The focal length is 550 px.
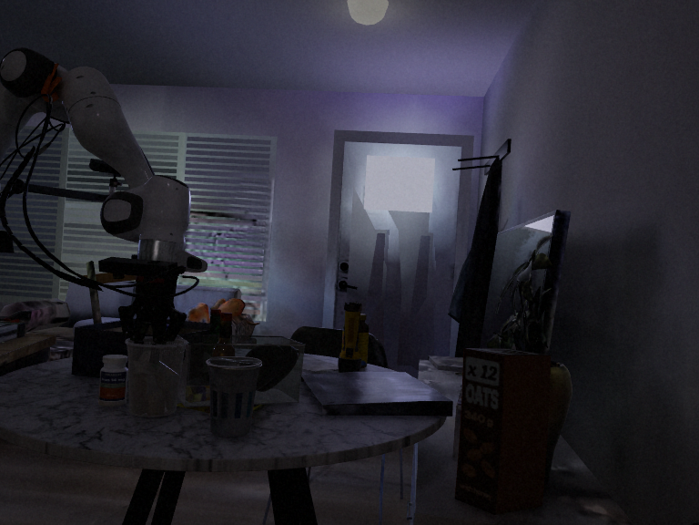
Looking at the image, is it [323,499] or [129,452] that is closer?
[129,452]

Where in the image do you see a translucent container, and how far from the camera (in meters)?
(154, 398), 1.026 meters

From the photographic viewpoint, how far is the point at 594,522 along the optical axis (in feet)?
3.335

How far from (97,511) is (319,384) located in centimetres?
149.1

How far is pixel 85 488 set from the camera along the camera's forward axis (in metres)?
2.412

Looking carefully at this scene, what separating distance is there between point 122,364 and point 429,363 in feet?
5.794

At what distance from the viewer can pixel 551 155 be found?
2.321 metres

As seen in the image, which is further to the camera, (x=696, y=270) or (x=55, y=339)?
(x=55, y=339)

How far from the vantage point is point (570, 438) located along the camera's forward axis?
6.124ft

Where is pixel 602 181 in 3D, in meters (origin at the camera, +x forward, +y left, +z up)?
(1.724, -0.787, 0.251)

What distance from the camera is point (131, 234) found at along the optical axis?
3.532 feet

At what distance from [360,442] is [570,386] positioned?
0.485 m

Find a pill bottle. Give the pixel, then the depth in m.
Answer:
[117,387], 1.080 m

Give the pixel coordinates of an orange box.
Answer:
[519, 405]

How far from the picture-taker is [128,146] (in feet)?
3.851

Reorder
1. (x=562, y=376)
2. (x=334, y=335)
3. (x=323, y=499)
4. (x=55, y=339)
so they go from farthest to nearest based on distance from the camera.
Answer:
(x=323, y=499)
(x=334, y=335)
(x=55, y=339)
(x=562, y=376)

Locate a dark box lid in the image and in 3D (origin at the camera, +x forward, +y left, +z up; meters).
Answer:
[382,391], at (1.239, -0.074, -0.290)

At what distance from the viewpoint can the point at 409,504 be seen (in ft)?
6.185

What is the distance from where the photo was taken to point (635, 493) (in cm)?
136.8

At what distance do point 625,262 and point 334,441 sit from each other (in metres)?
1.005

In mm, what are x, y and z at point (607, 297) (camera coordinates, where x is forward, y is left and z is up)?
(1623, -757, -103)
